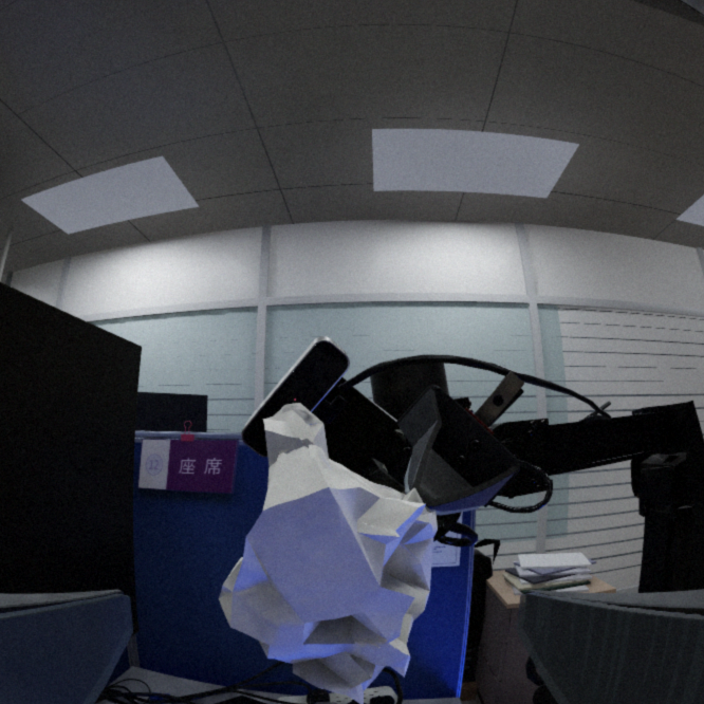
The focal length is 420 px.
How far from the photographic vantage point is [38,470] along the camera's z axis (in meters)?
0.272

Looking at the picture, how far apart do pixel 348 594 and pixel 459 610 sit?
0.600 meters

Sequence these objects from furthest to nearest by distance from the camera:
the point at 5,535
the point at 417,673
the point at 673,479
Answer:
the point at 417,673
the point at 673,479
the point at 5,535

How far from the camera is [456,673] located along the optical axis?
52.6 cm

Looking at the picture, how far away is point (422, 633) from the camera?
1.799ft

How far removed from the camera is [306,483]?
0.094 meters

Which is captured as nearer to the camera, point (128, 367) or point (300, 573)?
point (300, 573)

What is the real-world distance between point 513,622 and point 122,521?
1385 mm

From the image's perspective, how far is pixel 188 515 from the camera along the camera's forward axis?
61.0 cm

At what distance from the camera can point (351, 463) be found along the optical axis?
237 millimetres

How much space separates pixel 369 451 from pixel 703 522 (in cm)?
124.6

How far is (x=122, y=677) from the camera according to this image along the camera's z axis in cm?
49.4

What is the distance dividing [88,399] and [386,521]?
37.1 cm

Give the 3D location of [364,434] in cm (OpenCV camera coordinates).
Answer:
(0.7, 4.8, 23.8)

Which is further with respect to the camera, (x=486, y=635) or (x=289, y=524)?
(x=486, y=635)

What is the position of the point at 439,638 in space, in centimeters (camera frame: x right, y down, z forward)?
(14.9, 44.9, 54.5)

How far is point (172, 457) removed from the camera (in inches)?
24.64

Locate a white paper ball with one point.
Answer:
(330,569)
